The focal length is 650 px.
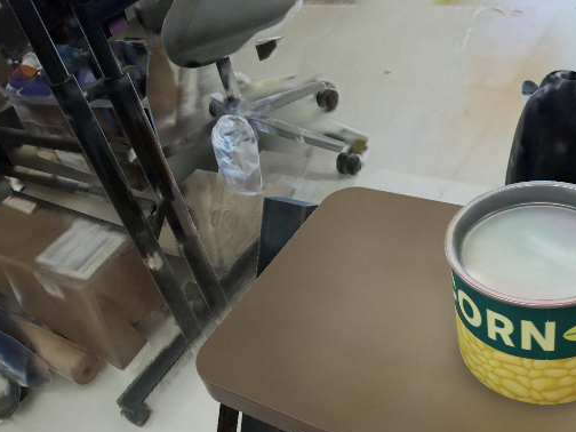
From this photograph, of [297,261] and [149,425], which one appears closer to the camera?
[297,261]

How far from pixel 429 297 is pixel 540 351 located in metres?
0.08

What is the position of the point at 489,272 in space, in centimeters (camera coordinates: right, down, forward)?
(7.2, 2.0, 22.8)

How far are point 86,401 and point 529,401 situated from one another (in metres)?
1.32

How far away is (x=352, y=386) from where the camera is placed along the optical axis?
10.36 inches

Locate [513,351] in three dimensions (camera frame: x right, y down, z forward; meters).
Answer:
(0.079, 0.048, 0.222)

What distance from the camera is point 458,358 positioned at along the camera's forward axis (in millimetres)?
261

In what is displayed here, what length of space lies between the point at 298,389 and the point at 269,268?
80mm

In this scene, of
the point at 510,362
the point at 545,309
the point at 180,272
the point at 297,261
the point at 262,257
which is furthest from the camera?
the point at 180,272

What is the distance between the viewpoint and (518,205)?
252 mm

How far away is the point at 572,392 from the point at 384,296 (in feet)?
0.31

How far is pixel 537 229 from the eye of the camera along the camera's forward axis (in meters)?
0.24

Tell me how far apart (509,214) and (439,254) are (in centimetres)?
6.6

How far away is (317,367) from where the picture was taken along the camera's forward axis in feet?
0.90

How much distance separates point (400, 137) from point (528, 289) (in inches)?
67.40

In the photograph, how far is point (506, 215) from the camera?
249 millimetres

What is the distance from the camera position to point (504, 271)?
0.744 ft

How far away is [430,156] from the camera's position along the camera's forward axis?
1.79 m

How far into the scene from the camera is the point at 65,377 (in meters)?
1.47

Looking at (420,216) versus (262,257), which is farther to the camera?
(262,257)

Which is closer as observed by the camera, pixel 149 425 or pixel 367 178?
pixel 149 425

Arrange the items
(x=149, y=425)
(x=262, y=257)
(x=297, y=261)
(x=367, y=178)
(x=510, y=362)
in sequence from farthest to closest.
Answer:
(x=367, y=178)
(x=149, y=425)
(x=262, y=257)
(x=297, y=261)
(x=510, y=362)

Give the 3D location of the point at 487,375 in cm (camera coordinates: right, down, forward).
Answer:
(7.6, 6.1, 24.2)
